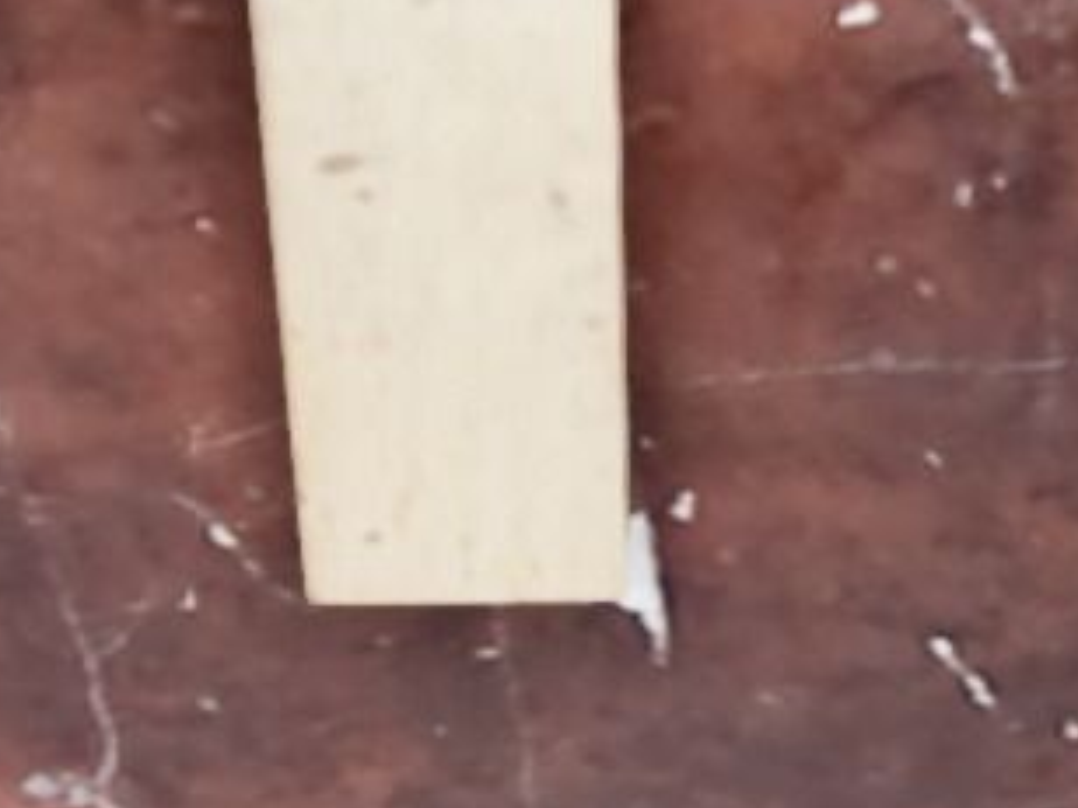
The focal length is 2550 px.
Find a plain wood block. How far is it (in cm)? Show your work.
Pixel: (418, 19)
Edge pixels: (262, 155), (622, 147)
Span in the image = sqrt((622 - 262)**2 + (155 - 147)**2) = 360 px
Physical span ~ 2.4 cm
Depth = focal length * physical span / span in the image = 2550 * 2.4 / 360 = 17.0 cm
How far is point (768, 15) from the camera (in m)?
0.18
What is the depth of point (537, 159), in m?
0.17
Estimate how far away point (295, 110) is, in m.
0.17
